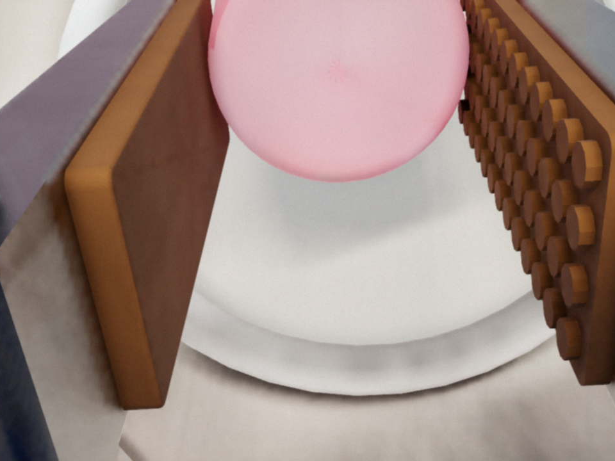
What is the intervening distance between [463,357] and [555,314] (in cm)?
5.3

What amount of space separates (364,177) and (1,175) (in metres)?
0.054

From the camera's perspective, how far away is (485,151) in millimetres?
85

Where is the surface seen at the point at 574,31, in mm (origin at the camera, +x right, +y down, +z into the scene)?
(22, -17, 64)

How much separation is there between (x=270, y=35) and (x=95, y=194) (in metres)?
0.042

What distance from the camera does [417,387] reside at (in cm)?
11.2

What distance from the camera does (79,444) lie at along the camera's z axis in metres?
0.049

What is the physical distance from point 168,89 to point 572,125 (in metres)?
0.034

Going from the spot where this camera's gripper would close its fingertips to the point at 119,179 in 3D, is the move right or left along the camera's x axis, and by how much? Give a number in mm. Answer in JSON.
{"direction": "left", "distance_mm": 16}

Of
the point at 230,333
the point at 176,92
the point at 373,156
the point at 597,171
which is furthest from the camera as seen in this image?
the point at 230,333

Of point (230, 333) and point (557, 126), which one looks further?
point (230, 333)

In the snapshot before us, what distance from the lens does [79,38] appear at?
0.129m

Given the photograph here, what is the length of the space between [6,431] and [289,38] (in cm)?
5.6

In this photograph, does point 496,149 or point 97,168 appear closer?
point 97,168

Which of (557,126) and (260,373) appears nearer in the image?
(557,126)

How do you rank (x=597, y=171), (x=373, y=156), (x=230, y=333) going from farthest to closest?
1. (x=230, y=333)
2. (x=373, y=156)
3. (x=597, y=171)

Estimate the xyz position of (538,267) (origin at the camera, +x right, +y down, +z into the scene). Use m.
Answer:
(0.019, 0.003, 0.064)

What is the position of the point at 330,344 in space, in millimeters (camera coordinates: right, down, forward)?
(3, 17, 114)

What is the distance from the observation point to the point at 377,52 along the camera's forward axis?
8.8 centimetres

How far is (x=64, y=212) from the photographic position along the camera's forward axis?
49mm

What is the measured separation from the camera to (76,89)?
2.43 inches

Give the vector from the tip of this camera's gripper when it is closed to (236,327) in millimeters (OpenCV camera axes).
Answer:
(-14, 36, 16)

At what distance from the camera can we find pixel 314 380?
11.2cm

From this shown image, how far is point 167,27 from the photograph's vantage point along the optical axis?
8.0 centimetres

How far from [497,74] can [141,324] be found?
46mm

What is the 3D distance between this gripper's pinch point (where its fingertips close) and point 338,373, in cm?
4.4
